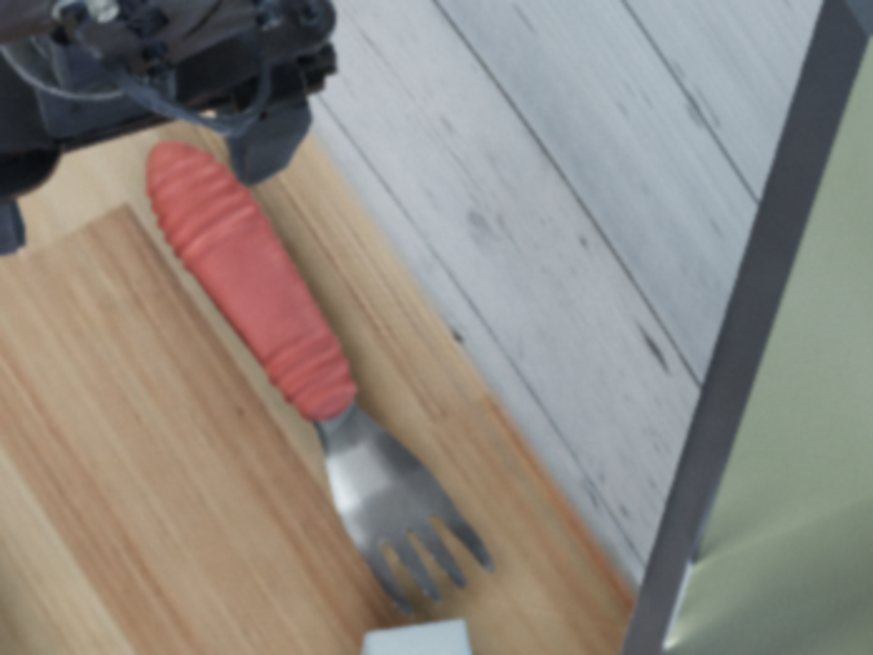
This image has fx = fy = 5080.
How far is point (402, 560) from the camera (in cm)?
120.5
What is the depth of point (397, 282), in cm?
123.8
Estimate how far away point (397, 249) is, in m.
1.242
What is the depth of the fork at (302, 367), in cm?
126.2
